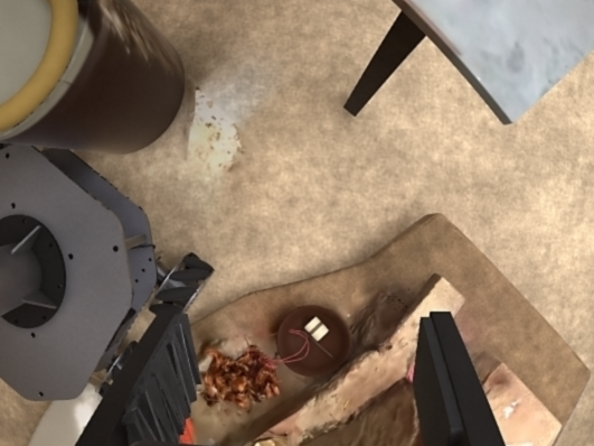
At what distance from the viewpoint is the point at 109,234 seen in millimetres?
786

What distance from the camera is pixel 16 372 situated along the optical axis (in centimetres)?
81.6

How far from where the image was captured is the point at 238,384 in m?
0.988

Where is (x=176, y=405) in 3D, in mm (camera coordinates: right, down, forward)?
(-37, 51, 112)

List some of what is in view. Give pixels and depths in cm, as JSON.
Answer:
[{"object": "yellow oval ring", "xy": [28, 94], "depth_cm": 49.5}, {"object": "dark brown bowl", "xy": [341, 346], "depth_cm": 96.8}]

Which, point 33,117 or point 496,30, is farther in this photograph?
point 33,117

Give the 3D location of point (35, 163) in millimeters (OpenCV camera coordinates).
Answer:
(-550, -147, 774)

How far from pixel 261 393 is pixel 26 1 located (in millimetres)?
982

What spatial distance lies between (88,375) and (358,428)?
2.035ft

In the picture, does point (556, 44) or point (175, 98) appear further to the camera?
point (175, 98)

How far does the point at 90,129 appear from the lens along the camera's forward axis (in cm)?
73.6

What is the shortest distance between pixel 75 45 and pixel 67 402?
39.58 inches

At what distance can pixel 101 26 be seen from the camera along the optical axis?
56.3 cm

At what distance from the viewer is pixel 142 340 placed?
0.113 metres

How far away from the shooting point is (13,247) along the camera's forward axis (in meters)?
0.744

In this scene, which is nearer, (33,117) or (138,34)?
(33,117)

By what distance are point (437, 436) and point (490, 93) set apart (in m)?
0.195

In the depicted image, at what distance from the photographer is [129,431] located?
0.084 m
